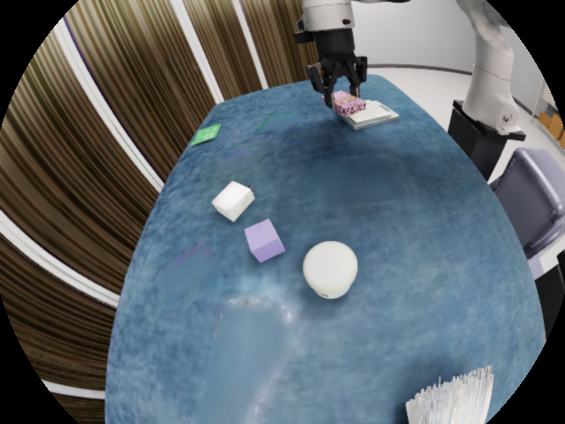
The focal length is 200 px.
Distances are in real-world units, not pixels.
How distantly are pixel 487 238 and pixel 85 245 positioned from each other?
962 millimetres

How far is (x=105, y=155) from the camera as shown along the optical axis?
0.499 m

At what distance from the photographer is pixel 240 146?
470mm

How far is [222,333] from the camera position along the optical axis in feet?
0.706

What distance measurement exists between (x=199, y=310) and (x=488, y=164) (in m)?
0.792

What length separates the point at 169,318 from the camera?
24.0cm

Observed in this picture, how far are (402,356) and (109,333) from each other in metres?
0.903

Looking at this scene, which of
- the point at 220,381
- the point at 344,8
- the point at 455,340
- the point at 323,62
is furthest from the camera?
the point at 323,62

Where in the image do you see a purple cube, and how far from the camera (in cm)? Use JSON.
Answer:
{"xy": [265, 246], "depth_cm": 24.3}

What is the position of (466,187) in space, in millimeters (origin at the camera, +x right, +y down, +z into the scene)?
(312, -41, 242)

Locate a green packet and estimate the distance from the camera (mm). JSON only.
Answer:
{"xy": [212, 133], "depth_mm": 560}

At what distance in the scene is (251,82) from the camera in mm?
1077

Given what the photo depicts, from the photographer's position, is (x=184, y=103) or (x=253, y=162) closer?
(x=253, y=162)

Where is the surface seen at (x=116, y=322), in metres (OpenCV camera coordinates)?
(-0.312, 0.207, 0.247)

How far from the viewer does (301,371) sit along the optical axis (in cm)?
17.0

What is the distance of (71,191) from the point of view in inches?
14.98

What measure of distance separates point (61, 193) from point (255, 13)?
1318 millimetres

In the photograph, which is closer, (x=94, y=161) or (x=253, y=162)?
(x=253, y=162)

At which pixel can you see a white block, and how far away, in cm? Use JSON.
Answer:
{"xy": [241, 200], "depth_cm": 31.6}

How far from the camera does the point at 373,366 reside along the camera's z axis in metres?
0.154

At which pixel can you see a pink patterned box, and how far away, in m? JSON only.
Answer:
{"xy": [349, 109], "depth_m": 0.347}
